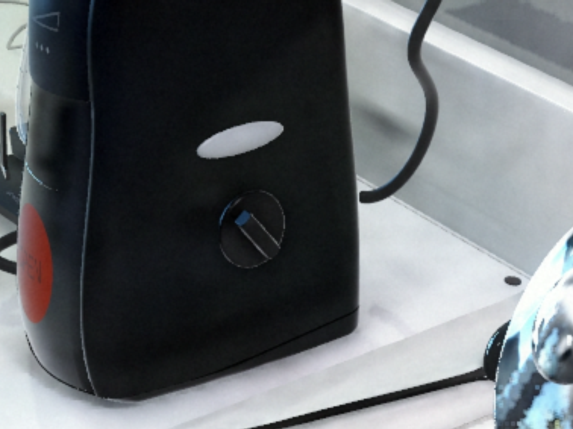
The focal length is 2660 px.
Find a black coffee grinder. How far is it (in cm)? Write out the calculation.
Pixel: (200, 187)
Edge pixels: (19, 200), (357, 200)
Size in the image = 357 - 19 = 338 px
Physical size ≈ 15.9 cm
Depth = focal length * physical size / size in the image = 2660 * 15.9 / 338 = 125.1 cm
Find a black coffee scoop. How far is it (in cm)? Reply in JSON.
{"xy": [490, 370], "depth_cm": 123.2}
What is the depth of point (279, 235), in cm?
123.7
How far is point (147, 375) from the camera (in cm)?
123.4
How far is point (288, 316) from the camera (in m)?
1.261
